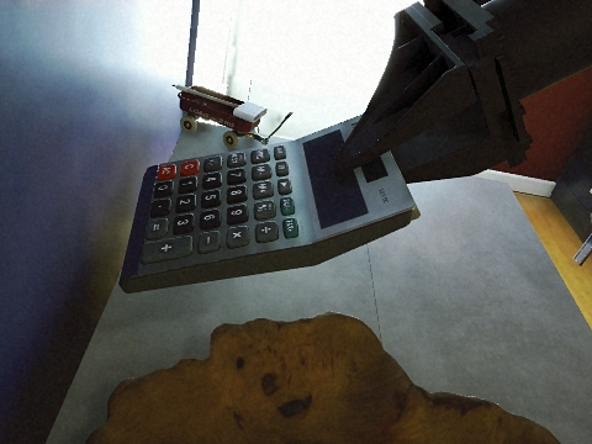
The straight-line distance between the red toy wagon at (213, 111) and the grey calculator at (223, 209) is 37.0 cm.
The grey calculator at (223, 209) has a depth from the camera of 27.5 cm.
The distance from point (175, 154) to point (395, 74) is 36.2 cm.
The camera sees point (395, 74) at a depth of 29.8 cm.
